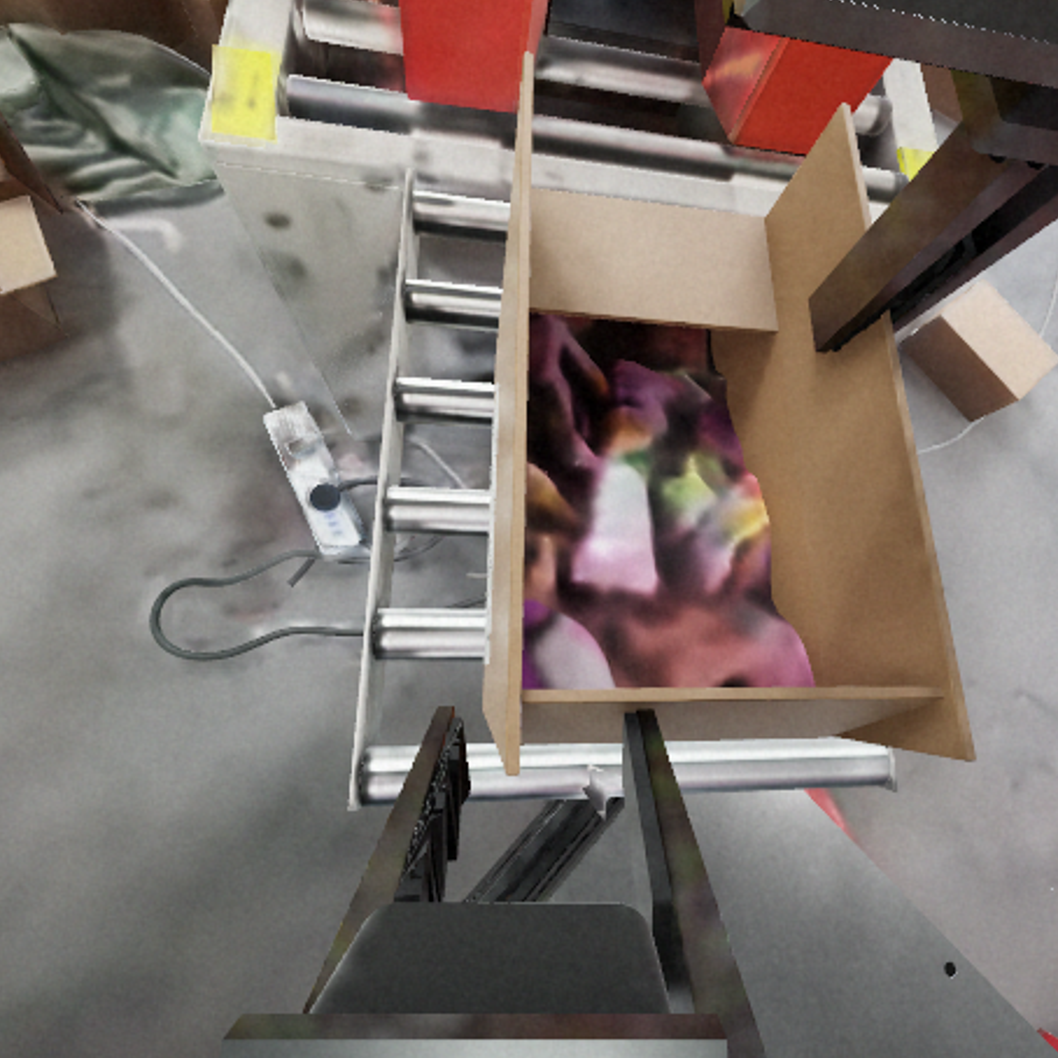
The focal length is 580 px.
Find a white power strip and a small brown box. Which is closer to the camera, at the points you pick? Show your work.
White power strip: at (327, 511), depth ≈ 82.0 cm
Small brown box: at (963, 341), depth ≈ 101.8 cm
Depths: 82.0 < 101.8
Answer: white power strip
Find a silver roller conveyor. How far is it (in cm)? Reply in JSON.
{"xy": [485, 217], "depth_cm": 37.5}
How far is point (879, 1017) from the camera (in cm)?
42.2
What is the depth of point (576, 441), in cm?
23.1
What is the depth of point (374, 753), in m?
0.279
